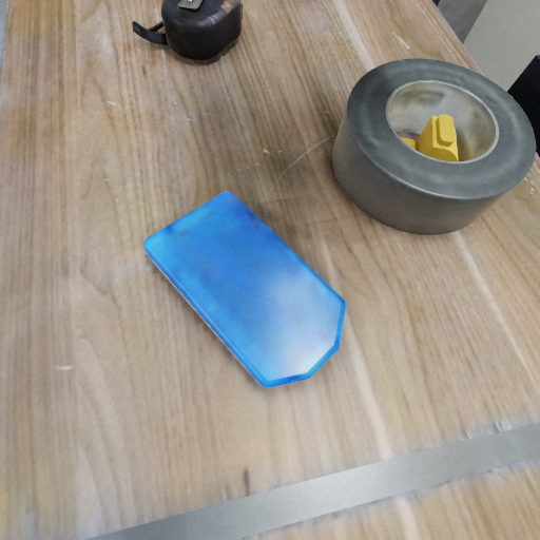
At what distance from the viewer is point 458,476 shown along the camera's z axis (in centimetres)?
18.9

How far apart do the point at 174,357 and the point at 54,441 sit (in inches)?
3.06

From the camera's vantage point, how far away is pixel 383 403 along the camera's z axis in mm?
203

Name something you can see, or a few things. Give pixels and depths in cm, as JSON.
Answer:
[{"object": "blue block", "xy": [229, 269], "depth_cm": 20.9}, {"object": "grey tape roll", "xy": [483, 127], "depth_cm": 24.6}, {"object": "black tape measure", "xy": [189, 39], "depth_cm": 29.4}]

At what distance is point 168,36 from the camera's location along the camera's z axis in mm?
303

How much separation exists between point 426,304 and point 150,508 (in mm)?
210

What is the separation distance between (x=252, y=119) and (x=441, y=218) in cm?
17.8

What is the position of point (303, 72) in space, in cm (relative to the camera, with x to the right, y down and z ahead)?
(3.2, -19.2, 31.9)

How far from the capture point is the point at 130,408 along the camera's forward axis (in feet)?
0.638

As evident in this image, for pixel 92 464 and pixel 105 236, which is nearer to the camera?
pixel 92 464

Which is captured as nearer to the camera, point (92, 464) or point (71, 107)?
point (92, 464)

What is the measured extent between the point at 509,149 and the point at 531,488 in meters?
0.213

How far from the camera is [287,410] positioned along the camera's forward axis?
0.198 metres

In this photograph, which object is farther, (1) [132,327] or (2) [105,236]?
(2) [105,236]

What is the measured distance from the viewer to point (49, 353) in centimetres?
20.4

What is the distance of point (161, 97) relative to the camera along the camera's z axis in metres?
0.296

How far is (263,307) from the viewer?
0.658 feet

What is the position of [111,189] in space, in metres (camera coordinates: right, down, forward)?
(-0.123, -0.063, 0.255)
